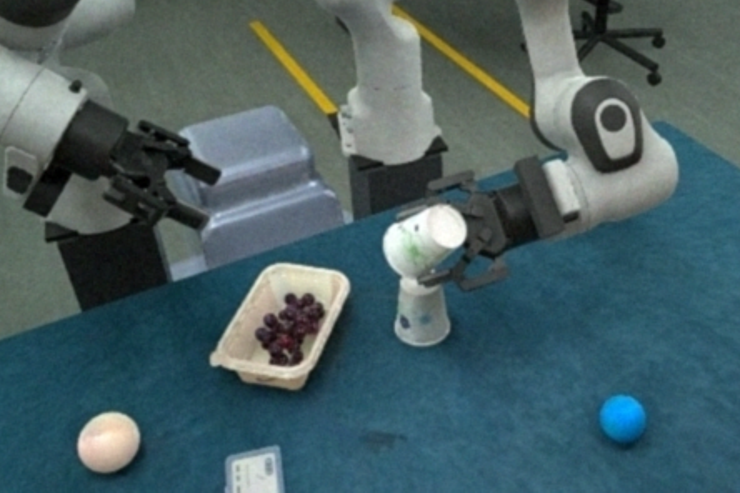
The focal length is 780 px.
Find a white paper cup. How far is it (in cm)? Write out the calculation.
Position in the image: (420, 253)
Edge pixels: (388, 259), (464, 221)
Apparent size = sqrt((464 - 388)^2 + (259 - 221)^2) = 85 px
Actual size: about 10.0 cm
Depth = focal length * actual size / apparent size = 780 * 10.0 / 85 = 91.8 cm
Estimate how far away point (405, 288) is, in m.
0.987
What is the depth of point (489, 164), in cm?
271.2
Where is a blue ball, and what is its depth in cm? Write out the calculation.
Position in the image: (630, 423)
Edge pixels: (622, 396), (622, 441)
Apparent size = 441 - 396 = 45 px
Actual size: about 4.8 cm
Depth = focal length * actual size / apparent size = 780 * 4.8 / 45 = 83.2 cm
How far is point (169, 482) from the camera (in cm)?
85.0
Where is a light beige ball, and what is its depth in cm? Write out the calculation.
Position in the image: (99, 447)
Edge pixels: (109, 413), (109, 471)
Apparent size = 471 - 413 = 58 px
Actual size: about 6.0 cm
Depth = focal length * actual size / apparent size = 780 * 6.0 / 58 = 80.7 cm
